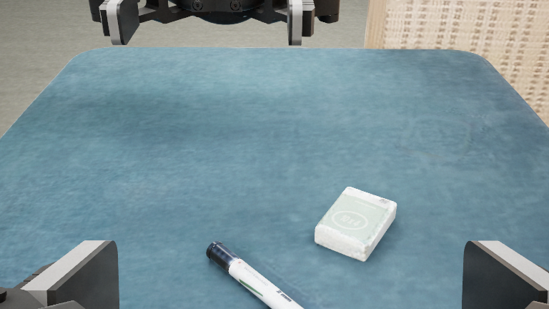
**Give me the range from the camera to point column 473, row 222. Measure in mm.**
525mm or so.

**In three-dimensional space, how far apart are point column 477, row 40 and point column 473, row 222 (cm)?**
Approximately 54.3cm.

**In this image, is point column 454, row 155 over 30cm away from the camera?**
yes

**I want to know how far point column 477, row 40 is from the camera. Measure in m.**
Roughly 0.964m.

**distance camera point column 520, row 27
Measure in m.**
Its depth is about 0.950m.

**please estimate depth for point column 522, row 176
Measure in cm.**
The camera is 59.5cm from point column 522, row 176.

